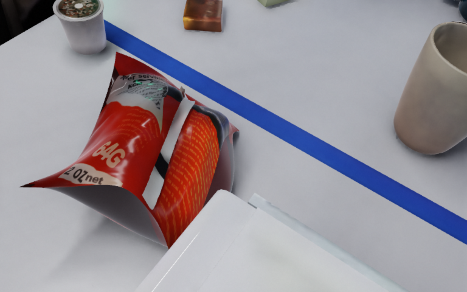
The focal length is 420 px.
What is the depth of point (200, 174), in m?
0.290
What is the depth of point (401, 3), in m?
0.562
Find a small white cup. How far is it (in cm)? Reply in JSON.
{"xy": [76, 19], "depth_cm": 39.6}
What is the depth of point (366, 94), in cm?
44.6
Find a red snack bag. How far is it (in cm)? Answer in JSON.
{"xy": [138, 178], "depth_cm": 26.3}
